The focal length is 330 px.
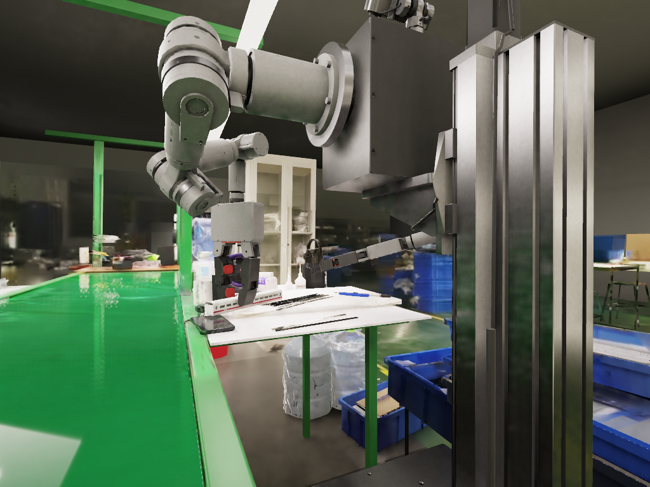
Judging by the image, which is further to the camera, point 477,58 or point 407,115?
point 407,115

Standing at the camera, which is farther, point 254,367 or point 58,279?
point 254,367

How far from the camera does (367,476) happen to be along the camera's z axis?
2.606 ft

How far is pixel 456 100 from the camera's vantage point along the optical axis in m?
0.469

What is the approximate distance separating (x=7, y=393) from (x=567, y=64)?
847 mm

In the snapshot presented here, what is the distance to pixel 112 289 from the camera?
1.517 m

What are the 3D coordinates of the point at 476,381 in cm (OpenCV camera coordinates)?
(20.0, 18.2, 43.6)

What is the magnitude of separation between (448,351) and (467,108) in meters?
1.332

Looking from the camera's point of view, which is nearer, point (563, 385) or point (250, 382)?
point (563, 385)

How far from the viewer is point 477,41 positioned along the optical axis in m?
0.483

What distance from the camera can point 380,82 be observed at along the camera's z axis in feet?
1.675

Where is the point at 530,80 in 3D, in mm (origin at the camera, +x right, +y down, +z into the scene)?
(248, -197, 398)

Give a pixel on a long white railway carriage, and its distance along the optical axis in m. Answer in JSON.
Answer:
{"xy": [213, 310], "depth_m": 0.889}

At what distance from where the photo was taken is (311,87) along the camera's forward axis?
0.513m

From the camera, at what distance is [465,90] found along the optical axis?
0.450m

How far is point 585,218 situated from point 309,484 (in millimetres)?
1414

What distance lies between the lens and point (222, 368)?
2552 millimetres

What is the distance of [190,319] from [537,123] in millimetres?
855
